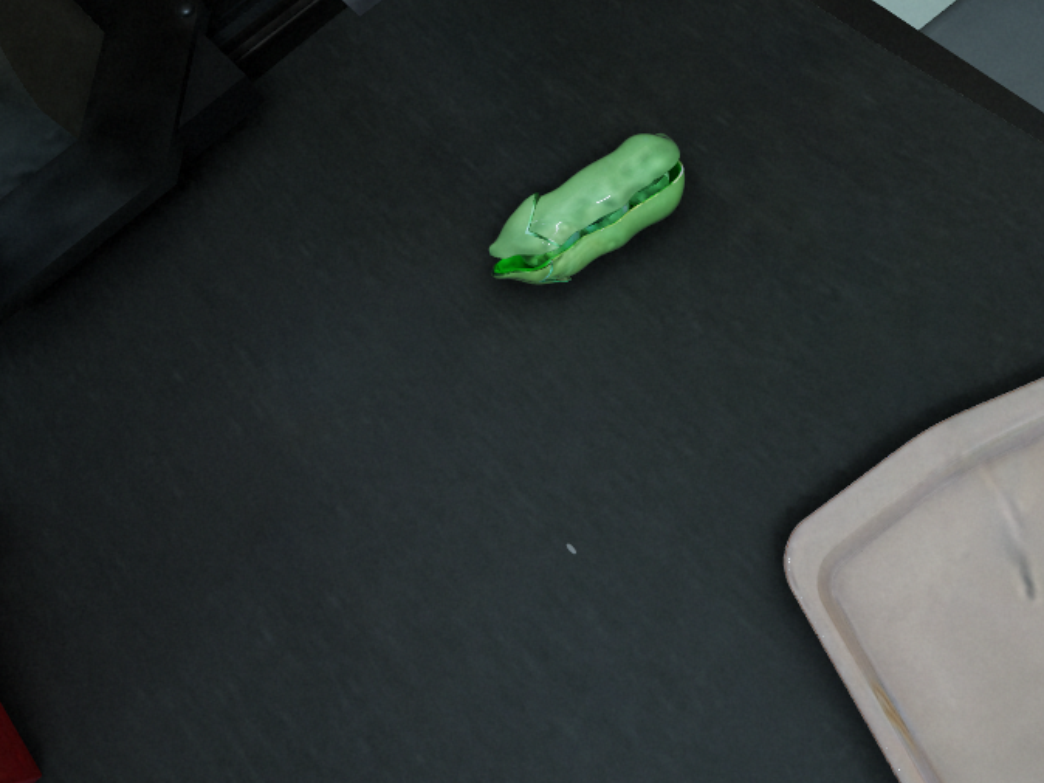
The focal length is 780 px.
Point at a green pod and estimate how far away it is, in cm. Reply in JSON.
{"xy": [576, 255], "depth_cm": 30.1}
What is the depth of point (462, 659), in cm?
27.4
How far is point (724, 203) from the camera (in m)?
0.326
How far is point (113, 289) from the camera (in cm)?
33.4
